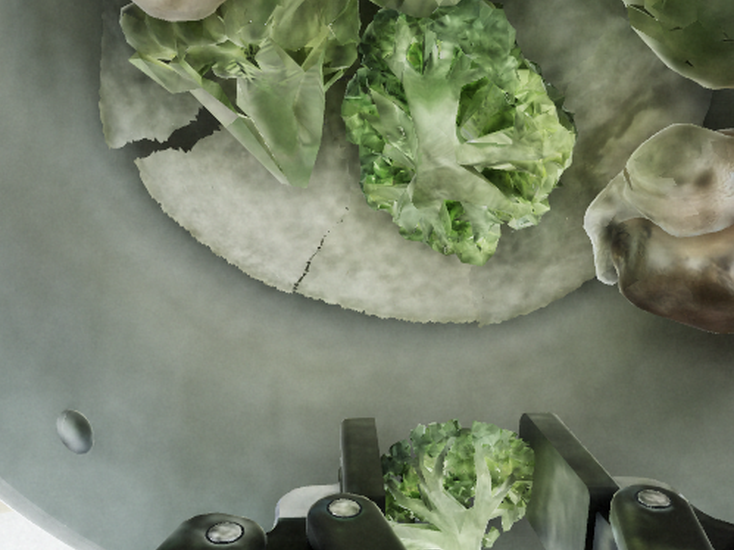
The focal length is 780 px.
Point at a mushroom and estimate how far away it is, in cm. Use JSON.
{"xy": [690, 255], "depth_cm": 17.6}
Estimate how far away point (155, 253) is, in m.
0.218
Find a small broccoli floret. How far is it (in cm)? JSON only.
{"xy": [447, 488], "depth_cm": 16.8}
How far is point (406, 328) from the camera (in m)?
0.243
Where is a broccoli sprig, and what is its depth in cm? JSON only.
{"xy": [321, 41], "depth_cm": 16.5}
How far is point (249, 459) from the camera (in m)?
0.197
